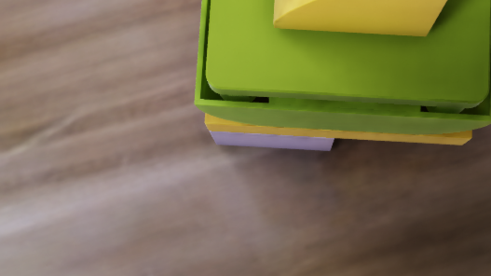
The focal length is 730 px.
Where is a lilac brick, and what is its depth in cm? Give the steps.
Position in the image: (218, 135)
Endpoints: (212, 137), (332, 144)
Apparent size = √((332 − 212)² + (144 − 137)²) = 120 px
True size ≈ 3.2 cm
Depth = focal length × true size ÷ apparent size = 730 × 3.2 ÷ 120 = 19.5 cm
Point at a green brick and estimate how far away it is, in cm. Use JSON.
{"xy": [241, 33], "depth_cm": 15.2}
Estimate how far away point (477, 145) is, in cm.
20.4
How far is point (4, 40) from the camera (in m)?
0.207
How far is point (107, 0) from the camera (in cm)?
20.9
